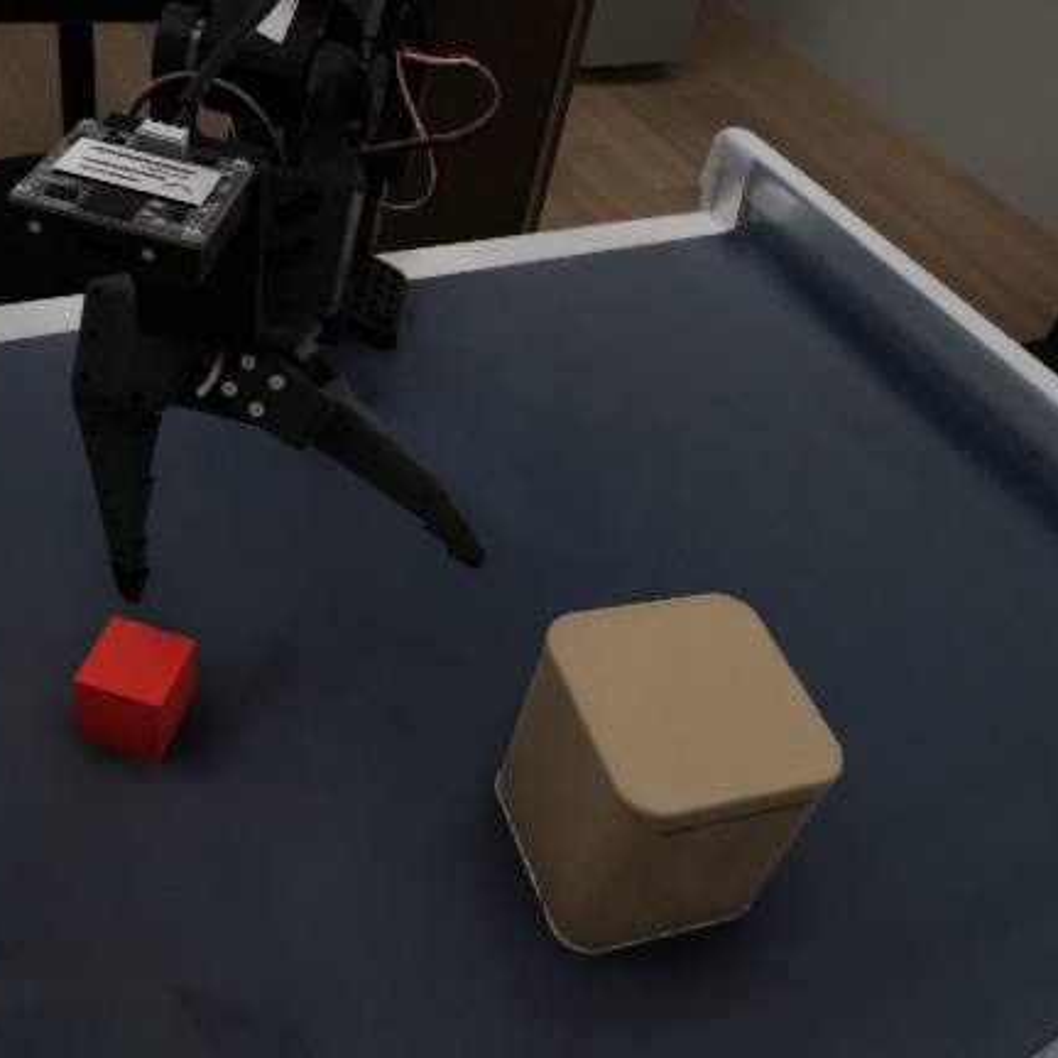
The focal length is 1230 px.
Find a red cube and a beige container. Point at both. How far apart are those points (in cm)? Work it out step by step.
Red cube: at (143, 694), depth: about 38.9 cm
Beige container: at (723, 743), depth: about 35.5 cm
Difference in the image plane: about 17.7 cm
Depth difference = 38.9 - 35.5 = 3.4 cm
Total distance = sqrt(difference in the image plane^2 + depth difference^2) = sqrt(17.7^2 + 3.4^2) = 18.0 cm
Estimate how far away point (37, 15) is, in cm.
101.8
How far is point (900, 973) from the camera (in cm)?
40.3
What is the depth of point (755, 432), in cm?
60.5
